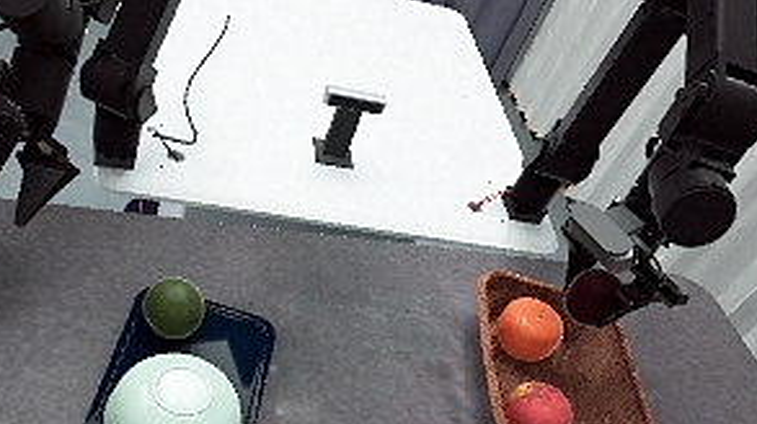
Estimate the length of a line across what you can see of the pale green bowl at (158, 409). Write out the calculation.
True size ≈ 13.0 cm
Edge pixels: (103, 418), (240, 418)
Size in pixels = 240 - 103 = 137 px
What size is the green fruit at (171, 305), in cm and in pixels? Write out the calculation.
True size ≈ 6.5 cm
Edge pixels: (152, 286), (196, 330)
Size in pixels = √((196 - 152)² + (330 - 286)²) = 62 px
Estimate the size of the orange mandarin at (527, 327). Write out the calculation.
True size ≈ 7.5 cm
Edge pixels: (506, 306), (551, 351)
Size in pixels = √((551 - 506)² + (351 - 306)²) = 64 px
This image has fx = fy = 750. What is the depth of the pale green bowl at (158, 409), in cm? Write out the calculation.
Distance = focal length · true size / size in pixels = 750 · 13.0 / 137 = 71.2 cm
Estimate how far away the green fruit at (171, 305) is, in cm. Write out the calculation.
Distance = focal length · true size / size in pixels = 750 · 6.5 / 62 = 78.6 cm
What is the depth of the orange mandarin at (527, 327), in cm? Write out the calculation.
Distance = focal length · true size / size in pixels = 750 · 7.5 / 64 = 87.9 cm
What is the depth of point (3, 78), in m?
0.677
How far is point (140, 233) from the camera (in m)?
0.925
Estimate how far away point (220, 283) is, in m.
0.907
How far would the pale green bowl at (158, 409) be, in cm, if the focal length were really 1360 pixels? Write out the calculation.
Distance = focal length · true size / size in pixels = 1360 · 13.0 / 137 = 129.1 cm
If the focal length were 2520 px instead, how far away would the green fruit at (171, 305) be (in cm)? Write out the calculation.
Distance = focal length · true size / size in pixels = 2520 · 6.5 / 62 = 264.2 cm
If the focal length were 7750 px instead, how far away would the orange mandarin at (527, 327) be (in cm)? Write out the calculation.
Distance = focal length · true size / size in pixels = 7750 · 7.5 / 64 = 908.2 cm
